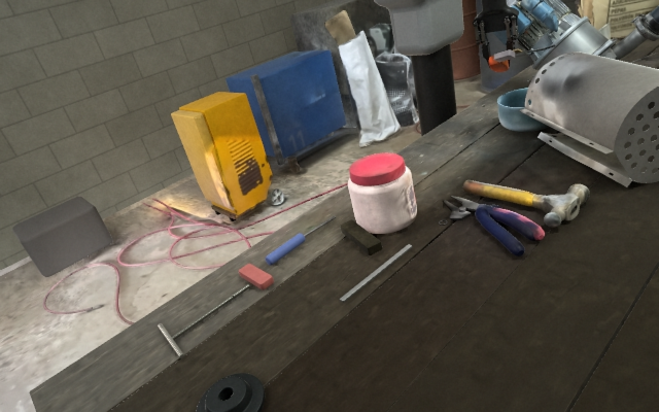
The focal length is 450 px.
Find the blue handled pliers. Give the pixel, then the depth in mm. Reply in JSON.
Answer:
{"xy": [534, 231], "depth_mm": 686}

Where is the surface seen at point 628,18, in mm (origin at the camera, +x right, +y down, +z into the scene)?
(961, -604, 1437)

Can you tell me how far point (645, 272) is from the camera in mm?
592

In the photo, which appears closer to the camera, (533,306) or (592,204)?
(533,306)

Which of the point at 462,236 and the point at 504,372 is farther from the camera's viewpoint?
the point at 462,236

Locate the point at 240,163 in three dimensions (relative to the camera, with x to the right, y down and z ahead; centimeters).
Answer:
(-54.7, -26.2, 274.6)

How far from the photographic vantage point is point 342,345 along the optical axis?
603 mm

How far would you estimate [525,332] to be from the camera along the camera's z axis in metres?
0.55

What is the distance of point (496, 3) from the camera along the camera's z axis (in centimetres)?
93.1

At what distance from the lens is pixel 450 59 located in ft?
4.73

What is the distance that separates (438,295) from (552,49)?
789 millimetres

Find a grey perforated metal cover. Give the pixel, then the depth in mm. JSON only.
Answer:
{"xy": [626, 111], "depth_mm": 696}

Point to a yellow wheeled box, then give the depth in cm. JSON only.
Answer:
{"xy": [237, 153], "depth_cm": 271.8}

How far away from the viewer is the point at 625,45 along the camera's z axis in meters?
1.08

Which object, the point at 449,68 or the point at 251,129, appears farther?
the point at 251,129

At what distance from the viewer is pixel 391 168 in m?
0.76

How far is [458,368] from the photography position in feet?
1.74

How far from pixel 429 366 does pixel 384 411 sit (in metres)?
0.08

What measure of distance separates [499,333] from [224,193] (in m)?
2.34

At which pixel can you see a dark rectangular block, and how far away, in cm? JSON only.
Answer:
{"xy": [367, 244], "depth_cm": 76.6}

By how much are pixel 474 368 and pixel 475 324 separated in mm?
69

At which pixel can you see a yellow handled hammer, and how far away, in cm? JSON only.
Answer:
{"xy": [577, 196], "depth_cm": 73.1}
